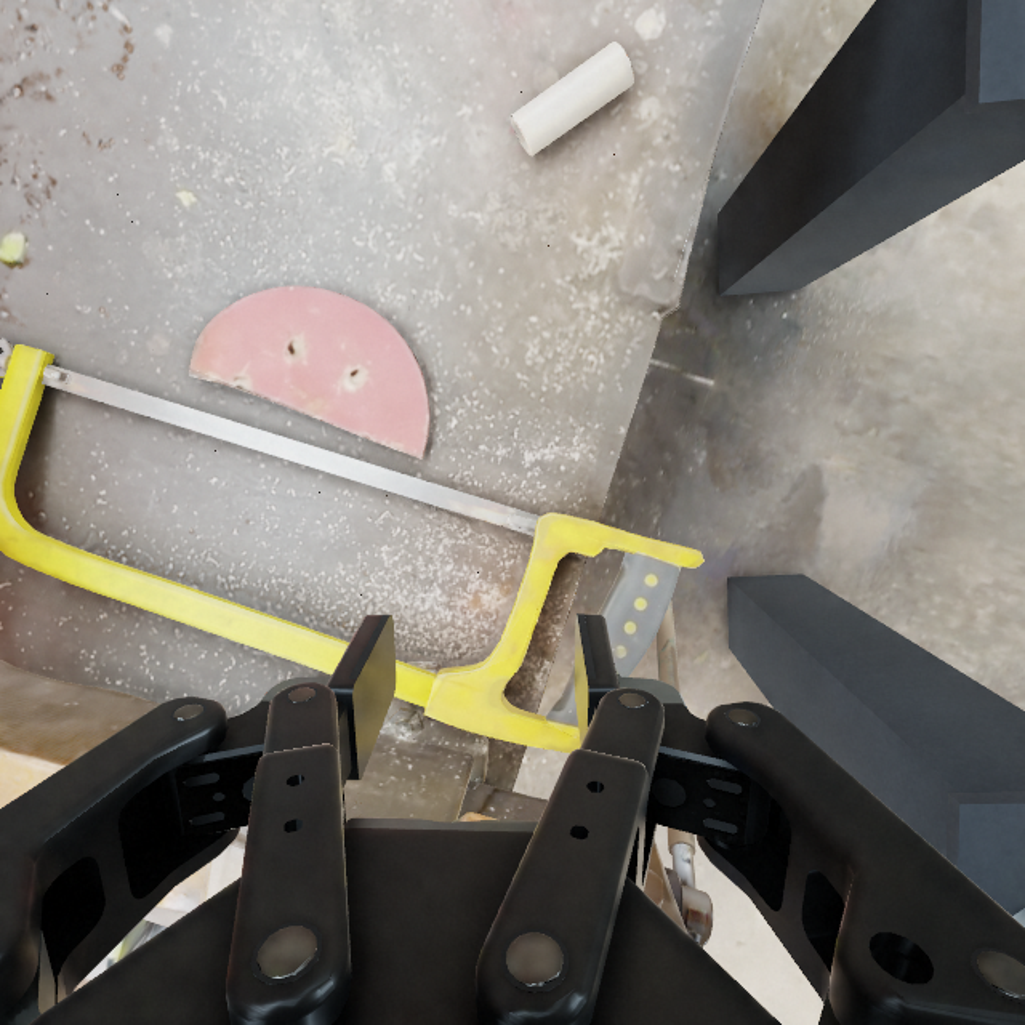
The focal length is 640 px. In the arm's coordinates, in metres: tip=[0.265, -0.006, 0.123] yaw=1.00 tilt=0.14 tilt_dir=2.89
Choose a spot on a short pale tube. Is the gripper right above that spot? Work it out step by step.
Short pale tube: at (586, 84)
Going straight down, the gripper lands at: (527, 524)
Gap right in the image ≈ 0.029 m
Gap up in the image ≈ 0.231 m
Image right, in the arm's axes = (cos(yaw), sin(yaw)) = (cos(1.00), sin(1.00)) = (0.540, 0.841)
Image up, in the arm's axes = (-sin(yaw), cos(yaw)) = (-0.841, 0.540)
Move = gap right × image right + gap up × image up = 0.029 × (0.540, 0.841) + 0.231 × (-0.841, 0.540) = (-0.179, 0.149) m
Goal = tip + move = (0.265, -0.006) + (-0.179, 0.149) = (0.086, 0.143) m
Length of the move = √((-0.179)² + 0.149²) = 0.233 m
Lined up (within 0.02 m)? 0.233 ≥ 0.02, so no
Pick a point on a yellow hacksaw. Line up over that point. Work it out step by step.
Yellow hacksaw: at (647, 588)
Going straight down, the gripper lands at: (527, 524)
Gap right in the image ≈ 0.068 m
Gap up in the image ≈ -0.034 m
Image right, in the arm's axes = (cos(yaw), sin(yaw)) = (cos(1.00), sin(1.00)) = (0.540, 0.841)
Image up, in the arm's axes = (-sin(yaw), cos(yaw)) = (-0.841, 0.540)
Move = gap right × image right + gap up × image up = 0.068 × (0.540, 0.841) + (-0.034) × (-0.841, 0.540) = (0.065, 0.039) m
Goal = tip + move = (0.265, -0.006) + (0.065, 0.039) = (0.330, 0.033) m
Length of the move = √(0.065² + 0.039²) = 0.076 m
Lined up to begin with (within 0.02 m)? 0.076 ≥ 0.02, so no
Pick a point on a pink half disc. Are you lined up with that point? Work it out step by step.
Pink half disc: at (341, 346)
Going straight down, the gripper lands at: (527, 524)
Gap right in the image ≈ -0.109 m
Gap up in the image ≈ 0.102 m
Image right, in the arm's axes = (cos(yaw), sin(yaw)) = (cos(1.00), sin(1.00)) = (0.540, 0.841)
Image up, in the arm's axes = (-sin(yaw), cos(yaw)) = (-0.841, 0.540)
Move = gap right × image right + gap up × image up = -0.109 × (0.540, 0.841) + 0.102 × (-0.841, 0.540) = (-0.145, -0.037) m
Goal = tip + move = (0.265, -0.006) + (-0.145, -0.037) = (0.120, -0.043) m
Length of the move = √((-0.145)² + (-0.037)²) = 0.150 m
Lined up (within 0.02 m)? 0.150 ≥ 0.02, so no
